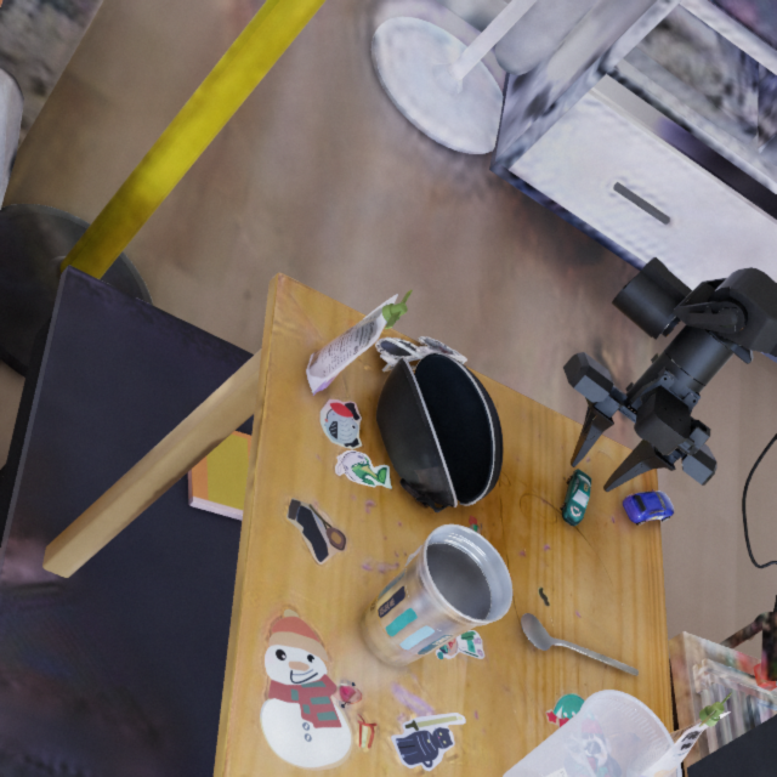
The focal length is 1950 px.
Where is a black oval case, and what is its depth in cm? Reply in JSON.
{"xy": [446, 446], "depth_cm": 197.0}
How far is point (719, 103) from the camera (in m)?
3.88
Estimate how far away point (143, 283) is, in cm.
320.0
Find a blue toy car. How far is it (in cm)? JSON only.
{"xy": [635, 505], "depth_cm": 208.9}
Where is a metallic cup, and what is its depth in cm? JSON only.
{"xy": [429, 599], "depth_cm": 169.4}
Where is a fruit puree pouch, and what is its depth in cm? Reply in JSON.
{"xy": [329, 366], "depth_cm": 189.0}
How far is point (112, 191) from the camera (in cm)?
332.0
